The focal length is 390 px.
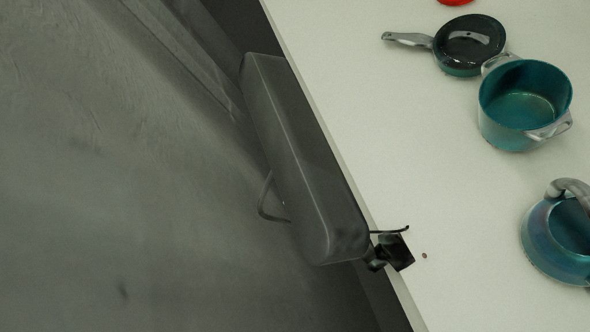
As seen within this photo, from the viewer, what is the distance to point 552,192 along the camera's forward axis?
0.485 meters

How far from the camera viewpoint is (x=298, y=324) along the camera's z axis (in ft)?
2.071

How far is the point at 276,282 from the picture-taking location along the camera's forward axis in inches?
24.55

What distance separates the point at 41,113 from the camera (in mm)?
325

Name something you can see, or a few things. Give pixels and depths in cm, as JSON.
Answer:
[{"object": "teal frying pan", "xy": [419, 42], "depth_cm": 70.2}, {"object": "teal pot", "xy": [516, 104], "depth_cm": 61.8}, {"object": "dark lid", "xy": [477, 35], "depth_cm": 64.0}]

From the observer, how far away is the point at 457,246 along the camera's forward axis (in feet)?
1.875

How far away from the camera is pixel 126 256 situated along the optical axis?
1.103 feet

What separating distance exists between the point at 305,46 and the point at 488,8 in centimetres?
35.4

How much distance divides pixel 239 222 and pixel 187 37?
63.2 cm

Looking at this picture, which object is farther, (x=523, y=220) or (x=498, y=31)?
(x=498, y=31)

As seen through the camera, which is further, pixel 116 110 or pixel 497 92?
pixel 497 92

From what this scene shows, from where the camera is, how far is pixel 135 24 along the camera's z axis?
74.2cm

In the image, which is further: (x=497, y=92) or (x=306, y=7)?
(x=306, y=7)

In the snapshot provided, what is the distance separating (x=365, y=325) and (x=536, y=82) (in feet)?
2.522

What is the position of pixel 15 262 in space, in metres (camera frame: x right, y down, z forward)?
(-0.174, 0.060, 0.244)

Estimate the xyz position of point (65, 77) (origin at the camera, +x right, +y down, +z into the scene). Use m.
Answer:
(-0.222, -0.085, 0.377)

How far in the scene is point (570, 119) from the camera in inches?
19.84

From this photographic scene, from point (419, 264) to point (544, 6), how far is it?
48.9 cm
